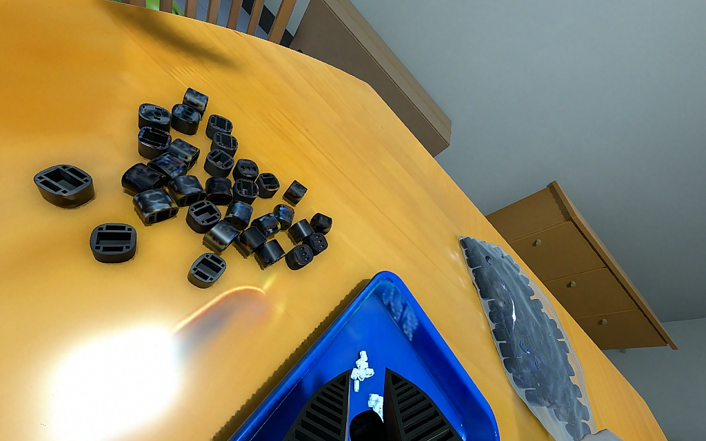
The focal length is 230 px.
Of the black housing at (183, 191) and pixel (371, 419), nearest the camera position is pixel (371, 419).
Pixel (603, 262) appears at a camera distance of 137.5 cm.
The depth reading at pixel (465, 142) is 165.8 cm.
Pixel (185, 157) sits 14.3 cm from the camera.
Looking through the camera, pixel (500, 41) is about 129.9 cm away.
